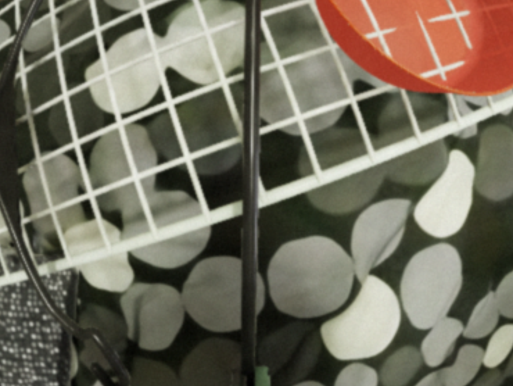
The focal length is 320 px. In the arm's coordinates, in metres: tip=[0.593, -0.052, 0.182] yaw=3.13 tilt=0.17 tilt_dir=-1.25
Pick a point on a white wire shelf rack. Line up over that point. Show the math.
White wire shelf rack: pixel (103, 253)
Going straight down, the gripper lands at: (259, 293)
Offset right in the picture: about -0.074 m
Offset up in the picture: about 0.059 m
Picture right, in the arm's axes = (cos(yaw), sin(yaw)) = (cos(3.13), sin(3.13)) = (-1.000, 0.012)
Picture up, in the arm's axes = (-sin(yaw), cos(yaw)) = (-0.012, -1.000)
Move = offset right * picture right + offset up * picture up = -0.074 * (-1.000, 0.012) + 0.059 * (-0.012, -1.000) = (0.073, -0.060) m
Target = tip + move = (0.593, -0.052) + (0.073, -0.060) = (0.666, -0.112) m
Distance to move = sqrt(0.073^2 + (-0.060)^2) = 0.094 m
Already lined up (within 0.02 m)? 0.094 >= 0.02, so no
